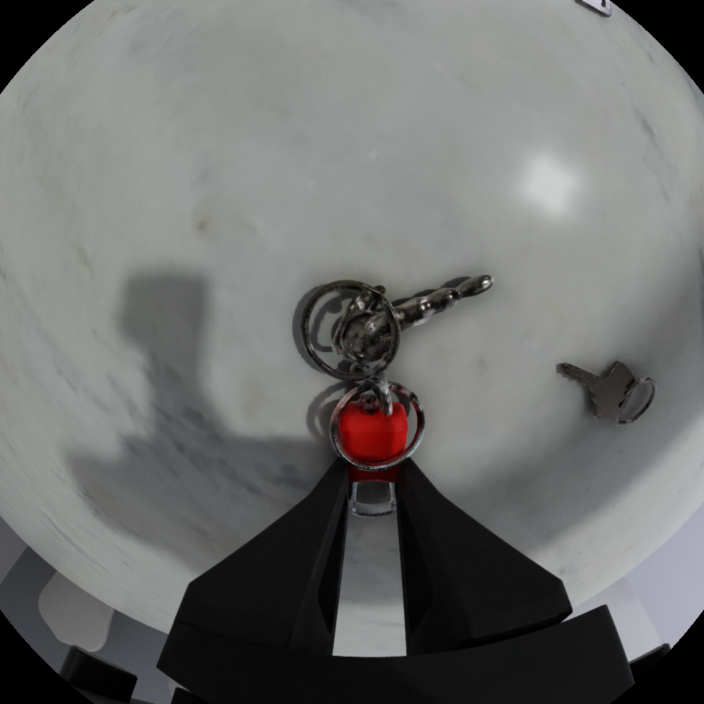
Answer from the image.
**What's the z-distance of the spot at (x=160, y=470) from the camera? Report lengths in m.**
0.120 metres

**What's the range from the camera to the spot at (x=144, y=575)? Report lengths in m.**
0.195 metres

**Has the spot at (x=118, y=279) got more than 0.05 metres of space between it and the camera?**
yep

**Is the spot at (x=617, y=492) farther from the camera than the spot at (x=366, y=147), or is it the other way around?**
the spot at (x=617, y=492)

